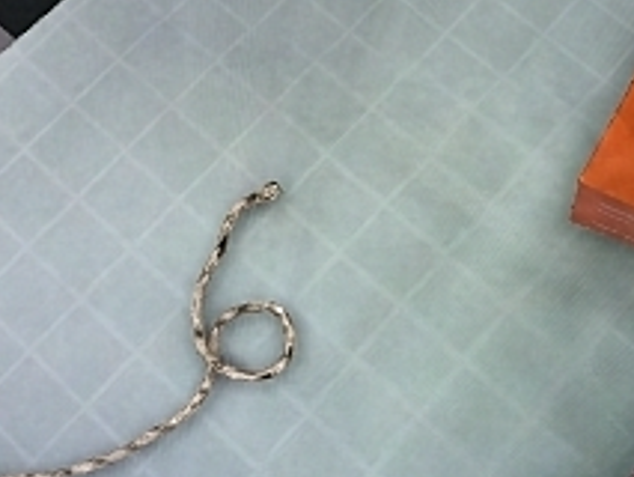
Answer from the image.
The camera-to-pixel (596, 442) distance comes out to 31.0 cm.
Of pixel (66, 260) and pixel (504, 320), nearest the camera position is pixel (504, 320).
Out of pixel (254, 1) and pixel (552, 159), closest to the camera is pixel (552, 159).
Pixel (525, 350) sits 33.2 cm from the camera.
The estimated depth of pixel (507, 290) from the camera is 34.3 cm.
